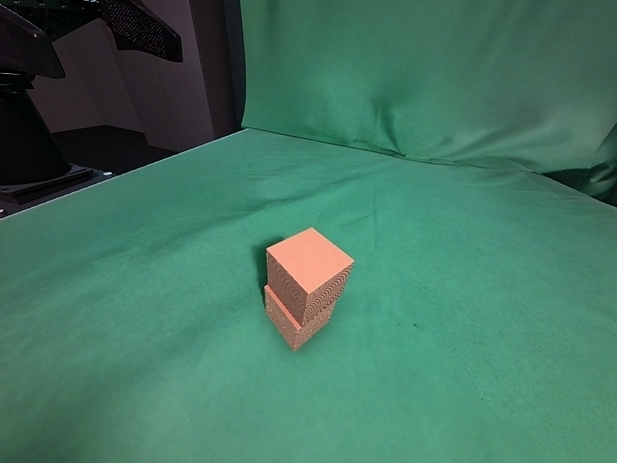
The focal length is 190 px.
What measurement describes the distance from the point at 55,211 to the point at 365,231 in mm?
300

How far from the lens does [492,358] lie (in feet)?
0.395

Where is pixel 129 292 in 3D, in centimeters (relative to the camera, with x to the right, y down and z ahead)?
(-12.0, 4.1, 12.8)

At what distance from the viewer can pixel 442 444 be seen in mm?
88

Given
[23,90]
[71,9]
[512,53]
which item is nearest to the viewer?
[71,9]

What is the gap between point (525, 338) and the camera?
0.436ft

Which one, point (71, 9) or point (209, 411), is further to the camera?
point (71, 9)

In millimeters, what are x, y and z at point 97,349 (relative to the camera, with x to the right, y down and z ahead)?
(-113, 63, 102)

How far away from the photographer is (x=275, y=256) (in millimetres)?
87

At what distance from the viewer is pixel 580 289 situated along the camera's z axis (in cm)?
17.6

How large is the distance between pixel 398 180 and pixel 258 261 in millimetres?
288

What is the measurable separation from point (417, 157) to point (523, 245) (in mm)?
278

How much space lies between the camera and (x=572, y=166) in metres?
0.397

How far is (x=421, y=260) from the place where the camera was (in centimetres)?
18.2

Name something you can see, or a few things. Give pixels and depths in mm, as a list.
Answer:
- cube block (298, 272): 81 mm

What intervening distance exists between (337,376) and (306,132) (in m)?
0.493

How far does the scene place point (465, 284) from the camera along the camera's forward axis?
0.166 m

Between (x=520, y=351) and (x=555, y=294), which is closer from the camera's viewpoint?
(x=520, y=351)
